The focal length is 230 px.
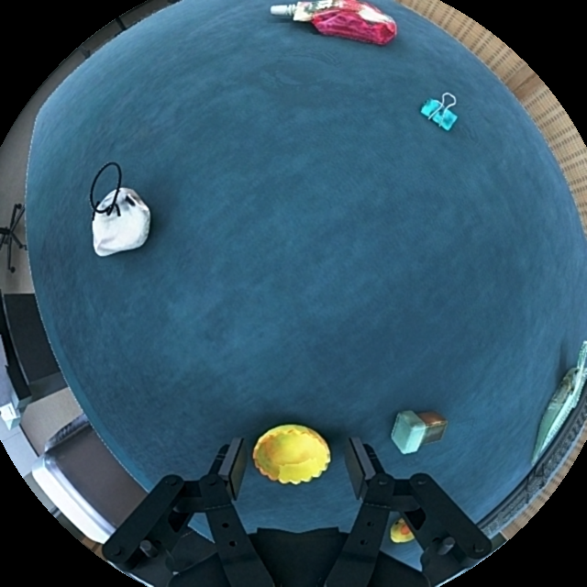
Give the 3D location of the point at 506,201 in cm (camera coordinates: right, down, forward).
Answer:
(19.3, -8.3, 12.6)

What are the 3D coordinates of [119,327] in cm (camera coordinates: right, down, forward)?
(-12.3, 2.4, 12.6)

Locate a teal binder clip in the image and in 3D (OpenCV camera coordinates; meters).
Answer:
(439, 114), at (0.121, -0.148, 0.116)

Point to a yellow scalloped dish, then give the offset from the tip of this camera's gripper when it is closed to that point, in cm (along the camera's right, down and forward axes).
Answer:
[278, 459], offset (-1.2, 1.1, 0.3)

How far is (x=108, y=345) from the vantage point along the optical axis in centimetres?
12.6

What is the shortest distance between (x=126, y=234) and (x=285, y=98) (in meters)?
0.146

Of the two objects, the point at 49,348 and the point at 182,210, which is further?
the point at 49,348

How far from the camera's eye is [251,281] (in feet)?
0.413

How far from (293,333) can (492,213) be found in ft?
0.615

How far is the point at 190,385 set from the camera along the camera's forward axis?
0.415 feet

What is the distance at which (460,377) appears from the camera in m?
0.128

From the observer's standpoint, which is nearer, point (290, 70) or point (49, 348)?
point (290, 70)

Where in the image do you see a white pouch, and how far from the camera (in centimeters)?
(128,223), 10.8 centimeters

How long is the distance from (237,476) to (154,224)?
16.0cm

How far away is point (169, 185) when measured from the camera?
0.124 meters

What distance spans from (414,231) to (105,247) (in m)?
0.196

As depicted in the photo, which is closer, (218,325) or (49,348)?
(218,325)

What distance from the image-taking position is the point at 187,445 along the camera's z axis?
0.418 feet

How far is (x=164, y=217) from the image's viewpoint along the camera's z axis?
125 mm

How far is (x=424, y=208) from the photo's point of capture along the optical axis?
0.413ft
